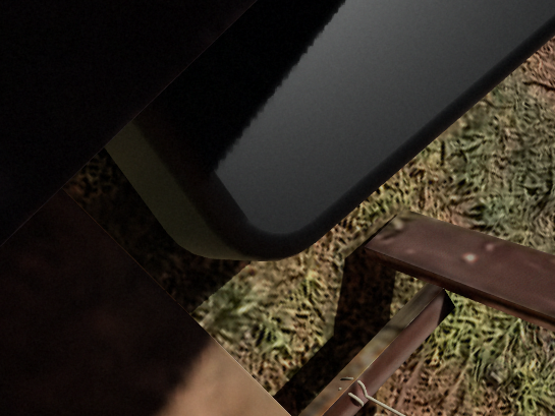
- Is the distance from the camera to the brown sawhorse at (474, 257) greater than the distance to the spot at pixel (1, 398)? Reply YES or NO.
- YES
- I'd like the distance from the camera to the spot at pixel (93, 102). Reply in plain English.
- Depth: 18.9 centimetres.
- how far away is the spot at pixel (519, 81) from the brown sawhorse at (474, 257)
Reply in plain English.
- Best guess: 33.5 centimetres.
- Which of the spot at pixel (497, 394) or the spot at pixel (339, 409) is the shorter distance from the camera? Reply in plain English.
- The spot at pixel (339, 409) is closer to the camera.
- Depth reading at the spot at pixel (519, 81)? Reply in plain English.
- It's roughly 117.2 centimetres from the lens.
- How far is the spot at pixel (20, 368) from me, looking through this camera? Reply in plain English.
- Around 24.8 centimetres.
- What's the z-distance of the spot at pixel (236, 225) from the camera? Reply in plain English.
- Estimated at 72.8 centimetres.
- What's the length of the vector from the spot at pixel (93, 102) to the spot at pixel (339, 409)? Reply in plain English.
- My estimate is 74.6 centimetres.
